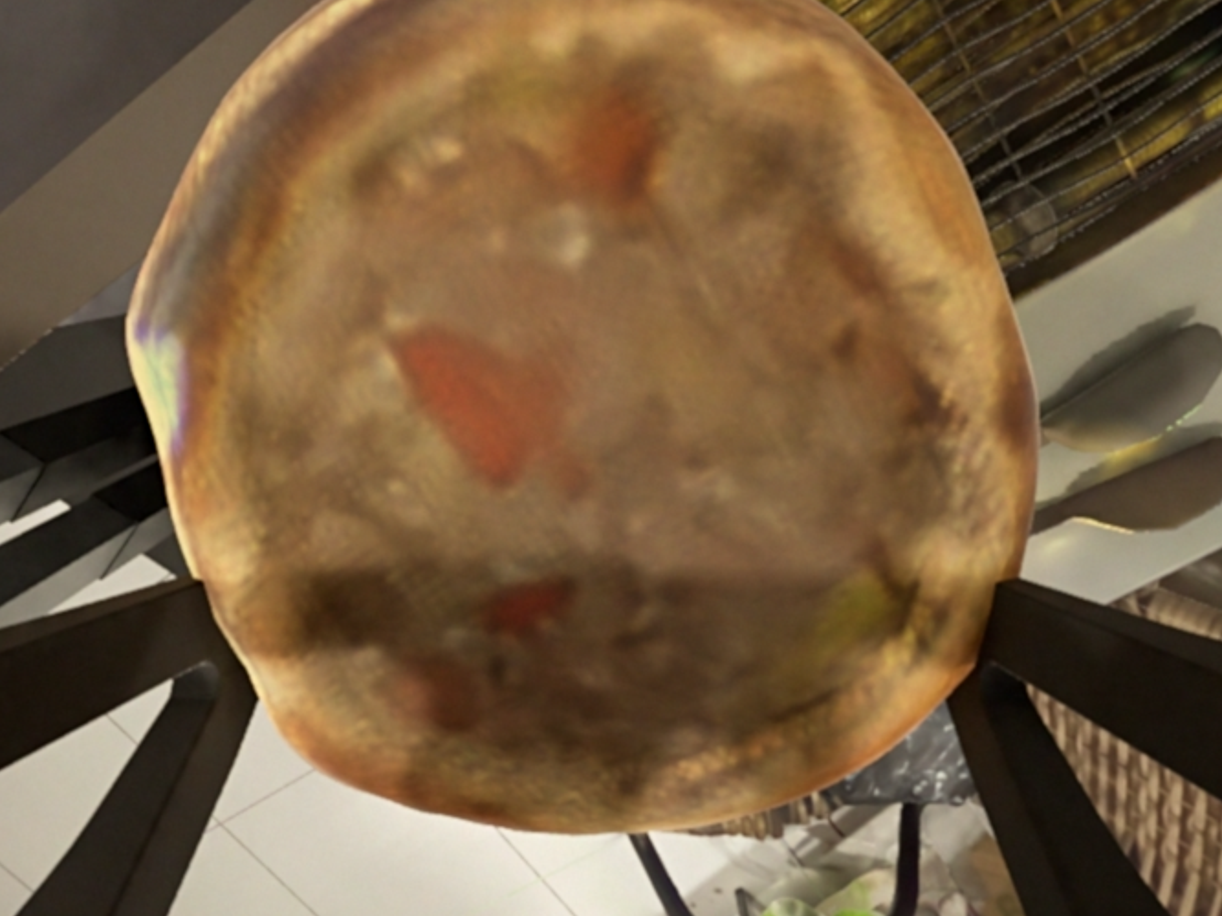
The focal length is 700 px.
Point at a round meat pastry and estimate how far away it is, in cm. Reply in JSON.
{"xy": [667, 356], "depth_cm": 7.8}
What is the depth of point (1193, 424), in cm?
35.0
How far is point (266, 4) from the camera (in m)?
0.238
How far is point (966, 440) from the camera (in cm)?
7.9
